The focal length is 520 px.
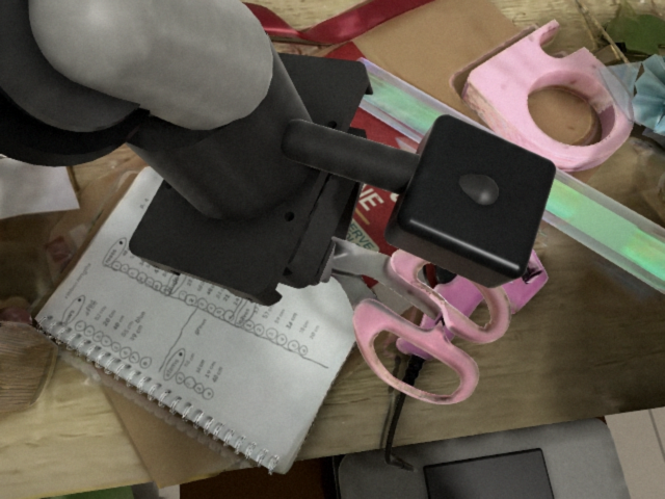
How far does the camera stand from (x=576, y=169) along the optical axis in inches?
16.05

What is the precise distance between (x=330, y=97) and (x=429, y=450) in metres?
0.788

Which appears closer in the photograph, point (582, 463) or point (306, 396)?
point (306, 396)

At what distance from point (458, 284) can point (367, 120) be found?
0.512ft

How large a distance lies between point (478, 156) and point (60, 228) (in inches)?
13.63

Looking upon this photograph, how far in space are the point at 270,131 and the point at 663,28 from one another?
17.77 inches

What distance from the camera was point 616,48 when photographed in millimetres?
432

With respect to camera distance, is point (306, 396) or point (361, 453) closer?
point (306, 396)

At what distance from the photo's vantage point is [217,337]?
0.361m

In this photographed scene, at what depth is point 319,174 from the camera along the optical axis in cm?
18.9

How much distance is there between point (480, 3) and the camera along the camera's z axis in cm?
46.5

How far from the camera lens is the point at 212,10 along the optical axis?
0.388 feet

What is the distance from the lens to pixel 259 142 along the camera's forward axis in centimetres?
16.2

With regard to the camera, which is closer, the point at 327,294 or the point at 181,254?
the point at 181,254

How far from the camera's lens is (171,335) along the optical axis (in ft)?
1.182

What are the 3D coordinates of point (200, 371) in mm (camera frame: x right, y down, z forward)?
(-90, 83, 353)

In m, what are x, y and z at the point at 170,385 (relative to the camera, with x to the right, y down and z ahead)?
(-0.108, 0.091, 0.349)
